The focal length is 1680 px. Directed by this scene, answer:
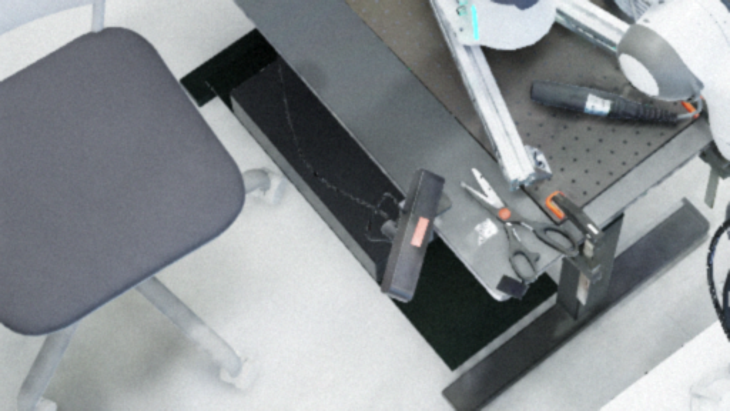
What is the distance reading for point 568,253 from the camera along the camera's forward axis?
2420mm

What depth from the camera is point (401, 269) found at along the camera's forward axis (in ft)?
7.02

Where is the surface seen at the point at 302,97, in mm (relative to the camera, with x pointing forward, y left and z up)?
(3210, 119, 206)

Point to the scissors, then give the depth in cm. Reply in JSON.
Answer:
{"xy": [504, 211], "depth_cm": 244.9}

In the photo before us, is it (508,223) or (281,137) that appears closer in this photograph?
(508,223)

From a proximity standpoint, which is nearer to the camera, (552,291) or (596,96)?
(596,96)

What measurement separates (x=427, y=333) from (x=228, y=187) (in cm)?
52.9

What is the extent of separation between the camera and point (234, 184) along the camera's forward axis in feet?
9.16

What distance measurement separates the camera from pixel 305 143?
3169 millimetres

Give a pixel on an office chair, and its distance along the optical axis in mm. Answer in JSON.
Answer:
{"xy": [80, 194], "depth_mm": 2785}

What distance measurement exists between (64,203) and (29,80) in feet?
0.83

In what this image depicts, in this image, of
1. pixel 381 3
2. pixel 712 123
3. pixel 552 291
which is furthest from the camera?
pixel 552 291

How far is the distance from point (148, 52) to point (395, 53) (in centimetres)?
53.8

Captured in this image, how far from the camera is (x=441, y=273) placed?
314.3 centimetres

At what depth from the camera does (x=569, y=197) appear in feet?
8.06

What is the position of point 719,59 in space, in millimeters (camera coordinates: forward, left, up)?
(2083, -440, 182)

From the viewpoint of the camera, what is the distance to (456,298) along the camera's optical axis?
3120 millimetres

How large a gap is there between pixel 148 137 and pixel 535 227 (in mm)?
740

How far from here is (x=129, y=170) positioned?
9.189 feet
